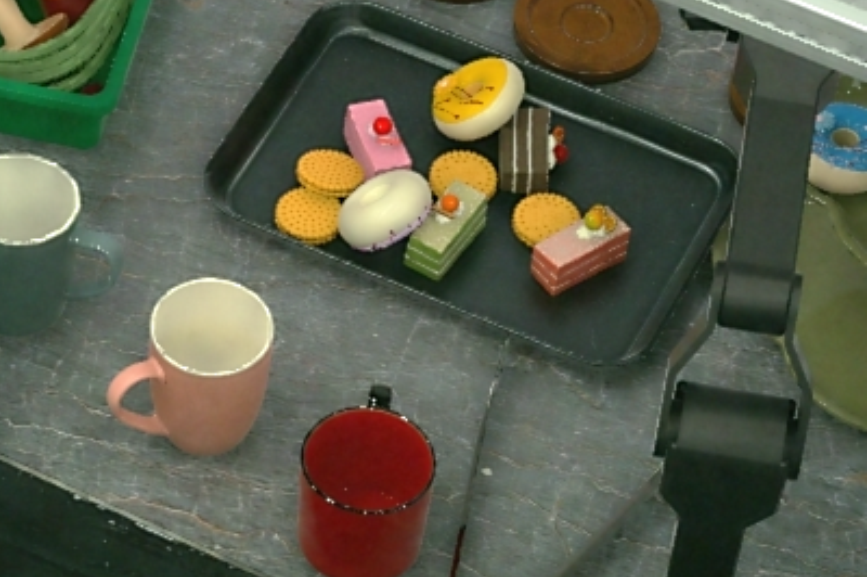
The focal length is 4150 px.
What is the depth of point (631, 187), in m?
2.976
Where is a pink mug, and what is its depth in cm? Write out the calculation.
Position in the image: (189, 356)
Edge pixels: (165, 435), (240, 286)
Apparent size = √((240 - 165)² + (435 - 286)²) = 167 px
Real size ≈ 11.4 cm
Depth = focal length · real size / apparent size = 4150 · 11.4 / 167 = 283.3 cm
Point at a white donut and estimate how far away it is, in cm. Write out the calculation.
Position in the image: (393, 218)
Edge pixels: (340, 232), (431, 187)
Apparent size = √((431 - 340)² + (232 - 187)²) = 102 px
Real size ≈ 7.1 cm
Depth = focal length · real size / apparent size = 4150 · 7.1 / 102 = 288.9 cm
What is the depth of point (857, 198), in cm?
280.3
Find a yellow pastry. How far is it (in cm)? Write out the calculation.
Position in the image: (467, 113)
Edge pixels: (433, 121), (522, 77)
Apparent size = √((522 - 433)² + (121 - 77)²) = 99 px
Real size ≈ 7.1 cm
Depth = focal length · real size / apparent size = 4150 · 7.1 / 99 = 297.6 cm
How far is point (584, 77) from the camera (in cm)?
303.8
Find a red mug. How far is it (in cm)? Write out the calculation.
Position in the image: (358, 484)
Edge pixels: (299, 482), (432, 487)
Apparent size = √((432 - 299)² + (487 - 482)²) = 133 px
Real size ≈ 8.7 cm
Depth = focal length · real size / apparent size = 4150 · 8.7 / 133 = 271.5 cm
